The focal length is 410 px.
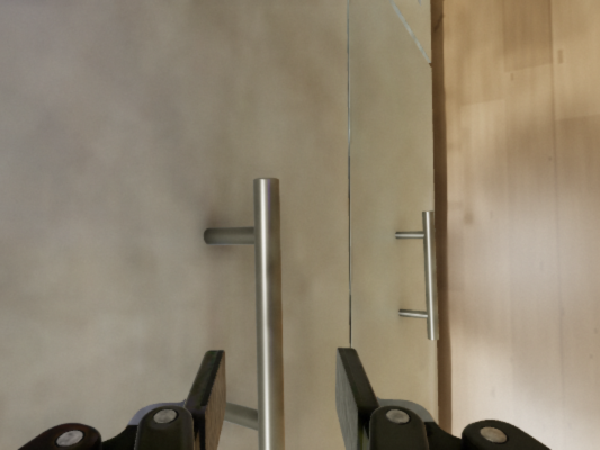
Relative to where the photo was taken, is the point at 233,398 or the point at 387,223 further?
the point at 387,223

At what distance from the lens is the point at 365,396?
0.106 meters

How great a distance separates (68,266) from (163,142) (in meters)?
0.063

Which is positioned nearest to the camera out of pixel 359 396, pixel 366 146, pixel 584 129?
pixel 359 396

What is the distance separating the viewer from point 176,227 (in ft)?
0.568

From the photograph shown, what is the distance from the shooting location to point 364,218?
0.362m

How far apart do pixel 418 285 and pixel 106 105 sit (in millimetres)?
439

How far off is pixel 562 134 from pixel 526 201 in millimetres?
107

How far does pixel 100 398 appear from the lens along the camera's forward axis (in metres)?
0.141

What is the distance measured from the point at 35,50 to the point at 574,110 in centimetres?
68.9

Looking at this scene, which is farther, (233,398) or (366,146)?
(366,146)

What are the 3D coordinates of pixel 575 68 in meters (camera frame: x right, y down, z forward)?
(0.395, -0.226, 0.613)

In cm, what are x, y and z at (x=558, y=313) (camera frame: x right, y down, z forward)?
(37.0, 12.6, 60.9)

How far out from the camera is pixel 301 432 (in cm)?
25.9

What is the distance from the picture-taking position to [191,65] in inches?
7.24

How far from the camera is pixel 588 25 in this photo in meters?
0.608

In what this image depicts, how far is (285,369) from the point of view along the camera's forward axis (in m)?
0.245
